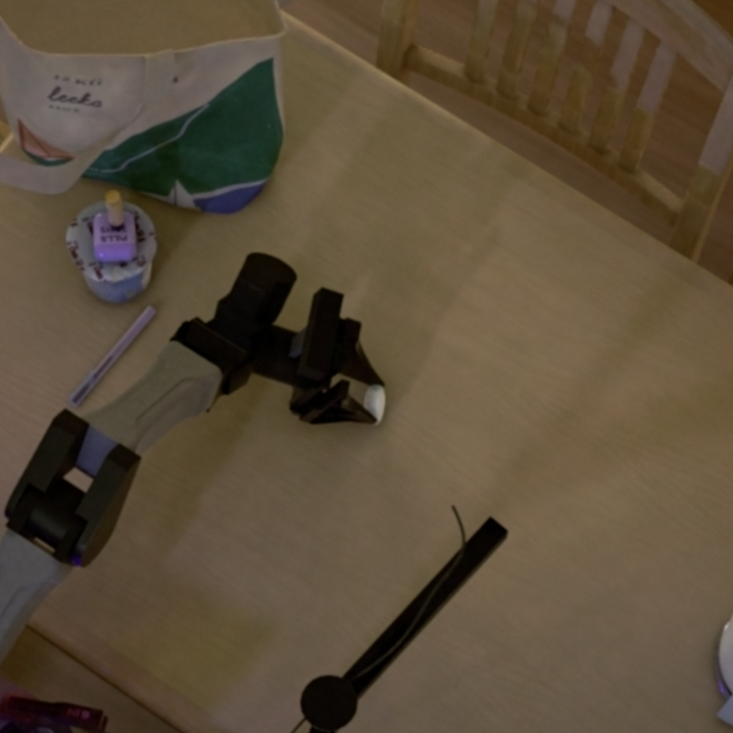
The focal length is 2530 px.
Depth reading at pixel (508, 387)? 2.77 metres
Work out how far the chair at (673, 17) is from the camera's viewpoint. 2.85 metres
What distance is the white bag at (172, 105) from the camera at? 2.66 metres
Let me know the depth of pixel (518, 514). 2.72 metres
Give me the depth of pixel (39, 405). 2.75 metres
